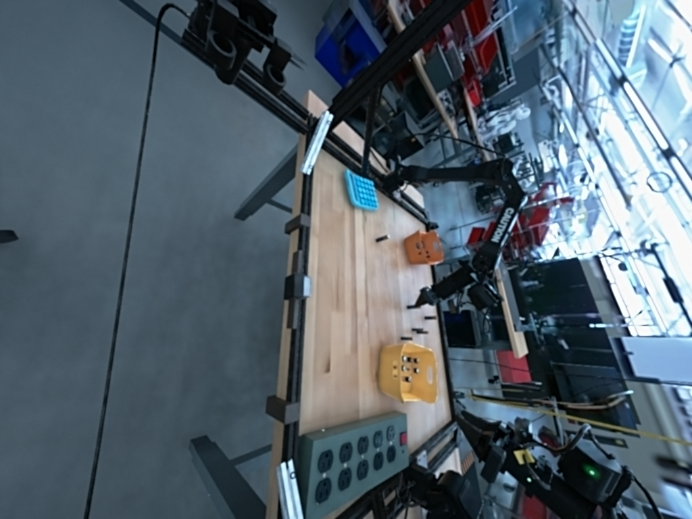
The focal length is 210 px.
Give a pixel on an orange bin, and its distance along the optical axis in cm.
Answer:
(430, 237), 94.8 cm

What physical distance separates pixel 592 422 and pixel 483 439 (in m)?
1.190

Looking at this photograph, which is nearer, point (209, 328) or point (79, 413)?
point (79, 413)

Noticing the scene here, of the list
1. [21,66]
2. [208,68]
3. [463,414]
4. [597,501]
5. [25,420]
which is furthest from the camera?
[208,68]

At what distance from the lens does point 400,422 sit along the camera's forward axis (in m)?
0.534

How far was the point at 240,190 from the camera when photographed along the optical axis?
4.198 feet

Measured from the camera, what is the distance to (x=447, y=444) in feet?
2.412

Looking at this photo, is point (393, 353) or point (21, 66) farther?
point (21, 66)

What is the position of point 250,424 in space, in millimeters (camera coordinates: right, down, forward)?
(-476, 820, 1035)

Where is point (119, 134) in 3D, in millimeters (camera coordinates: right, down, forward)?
(-1020, -564, 934)

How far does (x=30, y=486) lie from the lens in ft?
1.999

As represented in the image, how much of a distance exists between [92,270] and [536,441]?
1.395 metres

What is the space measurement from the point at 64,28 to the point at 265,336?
163.4 centimetres

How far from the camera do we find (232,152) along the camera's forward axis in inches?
51.27

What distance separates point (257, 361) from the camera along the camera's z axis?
3.691 ft

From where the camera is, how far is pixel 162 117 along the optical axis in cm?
107.0

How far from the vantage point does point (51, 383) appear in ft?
2.204

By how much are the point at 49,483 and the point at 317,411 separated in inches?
37.31

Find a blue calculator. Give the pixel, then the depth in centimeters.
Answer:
(359, 191), 66.8 centimeters
